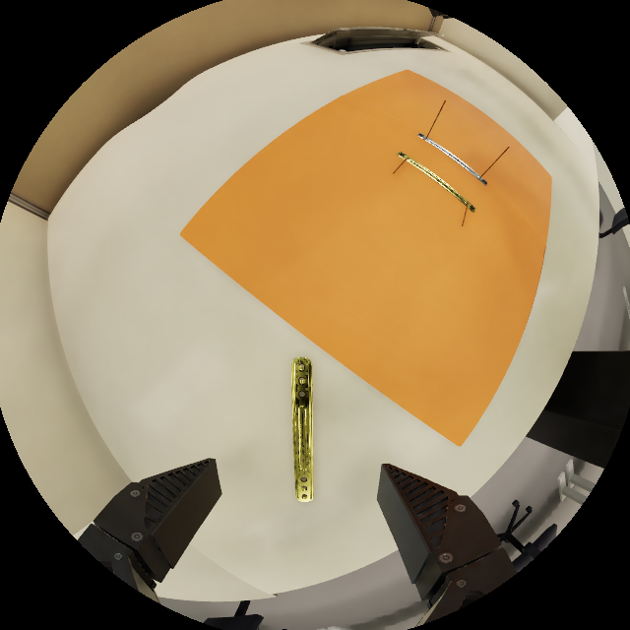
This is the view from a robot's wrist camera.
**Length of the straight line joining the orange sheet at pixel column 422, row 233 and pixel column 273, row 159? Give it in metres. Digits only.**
0.164

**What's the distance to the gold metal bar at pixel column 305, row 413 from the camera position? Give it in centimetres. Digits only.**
16.5

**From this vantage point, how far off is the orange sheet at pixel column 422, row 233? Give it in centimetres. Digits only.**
18.0

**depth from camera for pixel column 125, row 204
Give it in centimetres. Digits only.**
19.3

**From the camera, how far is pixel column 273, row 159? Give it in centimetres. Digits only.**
19.0

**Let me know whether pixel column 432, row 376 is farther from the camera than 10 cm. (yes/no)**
yes

